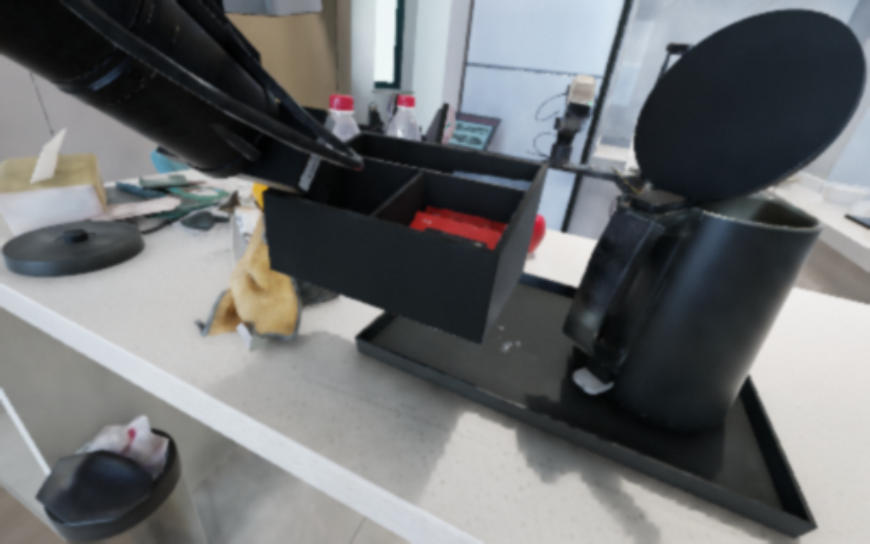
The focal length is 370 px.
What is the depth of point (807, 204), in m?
1.208
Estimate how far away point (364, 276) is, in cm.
23.0
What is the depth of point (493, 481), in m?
0.254
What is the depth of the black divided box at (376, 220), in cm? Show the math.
Actual size ≈ 18.0 cm
Opposite edges: (261, 193), (526, 257)
Size in the image = sqrt((526 - 261)^2 + (257 - 193)^2) = 273 px
Distance = focal length * actual size / size in the image = 370 * 18.0 / 273 = 24.4 cm
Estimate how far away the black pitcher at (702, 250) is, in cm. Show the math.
Actual size ≈ 28.8 cm
Opposite edges: (642, 419), (789, 8)
Size in the image = sqrt((789 - 642)^2 + (419 - 8)^2) = 436 px
Distance = focal length * actual size / size in the image = 370 * 28.8 / 436 = 24.4 cm
